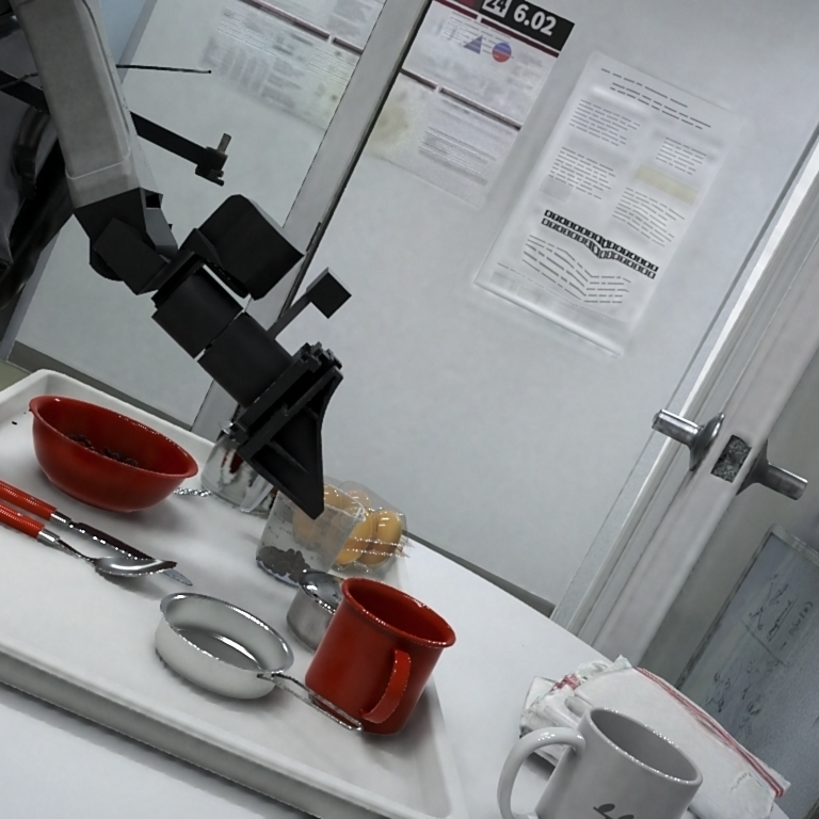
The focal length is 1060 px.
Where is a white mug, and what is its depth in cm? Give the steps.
Position in the image: (617, 758)
Edge pixels: (504, 763), (695, 763)
Size in the image = 695 - 504 = 191 px
Physical size ≈ 13.0 cm
Depth = focal length · physical size / size in the image = 1060 · 13.0 / 191 = 72.1 cm
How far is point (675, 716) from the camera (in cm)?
83.7
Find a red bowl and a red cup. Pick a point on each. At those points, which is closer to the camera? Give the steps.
Red bowl: at (105, 476), depth ≈ 89.7 cm
Red cup: at (388, 664), depth ≈ 73.0 cm
Compare the depths: 73.0 < 89.7
Answer: red cup
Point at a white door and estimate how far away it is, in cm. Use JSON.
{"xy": [757, 399], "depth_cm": 132.3}
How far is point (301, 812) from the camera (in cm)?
62.1
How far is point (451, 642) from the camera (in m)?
0.747
